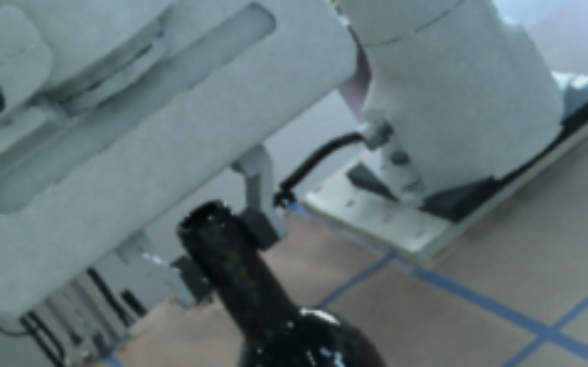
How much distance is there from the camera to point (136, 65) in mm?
468

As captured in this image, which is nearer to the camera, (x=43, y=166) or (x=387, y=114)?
(x=43, y=166)

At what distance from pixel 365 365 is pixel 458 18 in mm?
456

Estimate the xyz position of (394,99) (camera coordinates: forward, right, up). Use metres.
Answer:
(0.962, 0.084, 0.069)

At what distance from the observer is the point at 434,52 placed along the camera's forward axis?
927 millimetres

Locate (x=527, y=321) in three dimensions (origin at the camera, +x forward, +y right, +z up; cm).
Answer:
(80.6, 16.3, -9.6)

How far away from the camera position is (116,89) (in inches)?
18.39

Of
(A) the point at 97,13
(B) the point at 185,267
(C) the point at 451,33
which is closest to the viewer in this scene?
(A) the point at 97,13

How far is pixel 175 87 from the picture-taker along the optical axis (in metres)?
0.492

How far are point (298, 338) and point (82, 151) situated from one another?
0.133 metres

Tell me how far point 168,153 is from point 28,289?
0.268 feet

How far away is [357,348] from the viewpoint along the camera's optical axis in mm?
536

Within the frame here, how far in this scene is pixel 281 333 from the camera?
52.9cm

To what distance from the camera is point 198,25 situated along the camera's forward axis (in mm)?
489

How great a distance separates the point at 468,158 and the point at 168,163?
503mm

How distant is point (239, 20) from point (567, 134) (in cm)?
53.8

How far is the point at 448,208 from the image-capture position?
943mm

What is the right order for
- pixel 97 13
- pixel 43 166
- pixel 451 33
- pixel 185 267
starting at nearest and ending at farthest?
pixel 97 13 < pixel 43 166 < pixel 185 267 < pixel 451 33

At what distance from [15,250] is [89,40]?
94mm

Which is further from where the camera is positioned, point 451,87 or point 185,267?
point 451,87

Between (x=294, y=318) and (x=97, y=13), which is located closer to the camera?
(x=97, y=13)

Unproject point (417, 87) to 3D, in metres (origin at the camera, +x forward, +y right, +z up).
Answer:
(0.945, 0.100, 0.078)

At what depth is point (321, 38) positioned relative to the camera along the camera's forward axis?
1.681 feet
